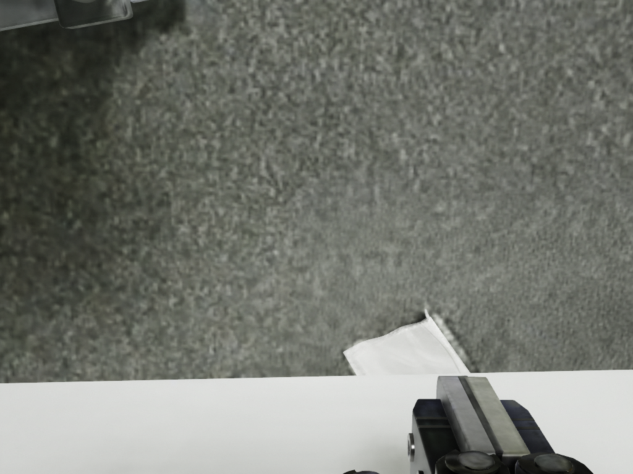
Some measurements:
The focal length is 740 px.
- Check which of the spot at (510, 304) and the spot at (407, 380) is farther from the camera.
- the spot at (510, 304)
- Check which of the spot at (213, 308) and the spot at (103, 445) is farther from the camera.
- the spot at (213, 308)
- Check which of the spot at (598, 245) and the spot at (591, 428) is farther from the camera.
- the spot at (598, 245)
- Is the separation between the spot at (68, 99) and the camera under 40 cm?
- no
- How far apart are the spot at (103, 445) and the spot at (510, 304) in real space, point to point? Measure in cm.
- about 86.3 cm
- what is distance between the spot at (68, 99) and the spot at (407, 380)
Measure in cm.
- about 74.5 cm
